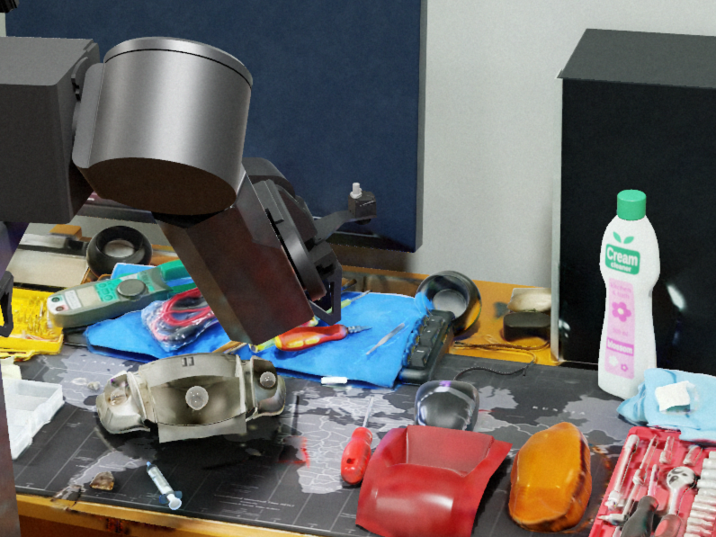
What's the range from the camera to the surface at (138, 358), in m? Number only. 2.38
Please report the distance between the lens and the light blue cloth at (712, 407). [m] Number only. 2.17
how far apart the light blue cloth at (712, 407) and the red handled screwdriver at (350, 463)
[m] Number only. 0.39
Tell me if the red handled screwdriver at (350, 463) is beyond 5 m from the camera. Nope.
What is the Euclidean distance between the white bottle at (622, 362) and the surface at (630, 146), in m? Number only. 0.23
How far apart, point to point, are the surface at (222, 395) and the surface at (628, 264), in m? Number only. 0.45
How far is the surface at (60, 240) away from the surface at (138, 358), in m? Number only. 0.31
how far apart the surface at (335, 20) and the surface at (137, 307)
[m] Number only. 0.41
